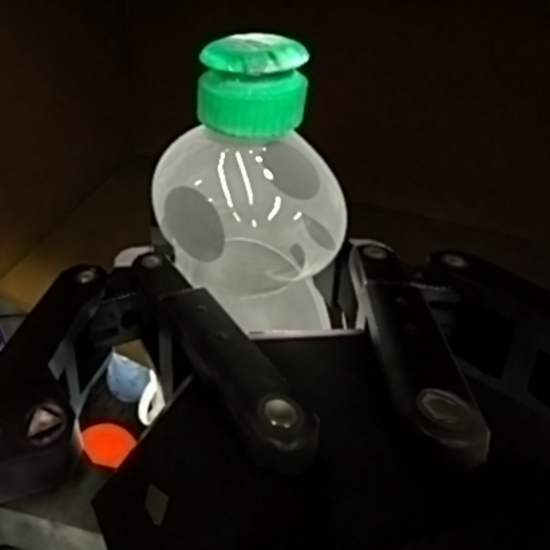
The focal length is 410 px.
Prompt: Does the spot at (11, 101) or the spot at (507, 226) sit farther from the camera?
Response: The spot at (507, 226) is further away.

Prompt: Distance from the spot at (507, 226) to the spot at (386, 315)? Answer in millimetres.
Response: About 439 millimetres, straight-line.

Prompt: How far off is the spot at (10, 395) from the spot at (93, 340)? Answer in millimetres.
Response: Estimated: 39 millimetres.

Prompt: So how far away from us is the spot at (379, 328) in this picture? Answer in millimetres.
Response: Roughly 100 millimetres from the viewpoint.

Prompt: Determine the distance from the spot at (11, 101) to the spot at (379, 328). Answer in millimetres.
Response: ~328 millimetres

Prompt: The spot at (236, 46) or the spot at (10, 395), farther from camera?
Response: My answer is the spot at (236, 46).

